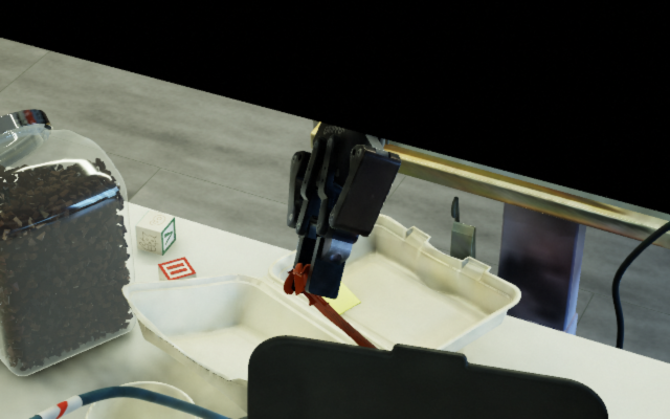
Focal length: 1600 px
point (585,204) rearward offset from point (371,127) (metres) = 1.198
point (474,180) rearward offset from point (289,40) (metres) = 1.246
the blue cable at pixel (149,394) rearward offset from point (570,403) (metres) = 0.165
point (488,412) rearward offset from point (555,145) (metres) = 0.358
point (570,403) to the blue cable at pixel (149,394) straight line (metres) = 0.328
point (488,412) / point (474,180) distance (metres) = 0.935
